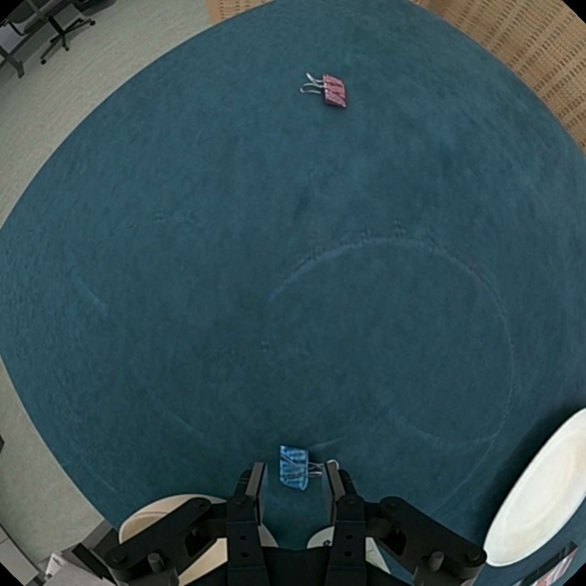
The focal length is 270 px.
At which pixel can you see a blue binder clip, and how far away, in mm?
(296,475), 152 mm

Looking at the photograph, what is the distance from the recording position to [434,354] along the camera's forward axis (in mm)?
166

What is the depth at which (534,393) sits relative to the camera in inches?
6.34

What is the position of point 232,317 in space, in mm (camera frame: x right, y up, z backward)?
(-38, -16, -171)

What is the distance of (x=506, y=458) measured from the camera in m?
0.157

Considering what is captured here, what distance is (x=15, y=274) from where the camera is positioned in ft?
0.585

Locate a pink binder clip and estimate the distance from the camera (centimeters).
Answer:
(332, 90), 17.4 centimeters

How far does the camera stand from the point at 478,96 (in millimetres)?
183

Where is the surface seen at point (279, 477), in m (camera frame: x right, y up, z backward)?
(-0.010, -0.129, -0.162)

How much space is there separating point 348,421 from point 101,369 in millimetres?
185

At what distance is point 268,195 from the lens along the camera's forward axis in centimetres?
17.7

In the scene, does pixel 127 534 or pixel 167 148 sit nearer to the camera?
pixel 127 534

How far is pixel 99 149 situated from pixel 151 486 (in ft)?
0.977

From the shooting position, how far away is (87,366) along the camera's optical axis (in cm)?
17.0

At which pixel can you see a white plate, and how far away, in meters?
[567,436], 0.145 meters

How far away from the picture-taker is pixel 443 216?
0.174 metres

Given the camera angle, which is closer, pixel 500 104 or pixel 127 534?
pixel 127 534

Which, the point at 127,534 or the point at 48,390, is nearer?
the point at 127,534

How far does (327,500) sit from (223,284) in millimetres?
144

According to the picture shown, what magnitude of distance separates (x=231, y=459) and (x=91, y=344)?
5.41 inches
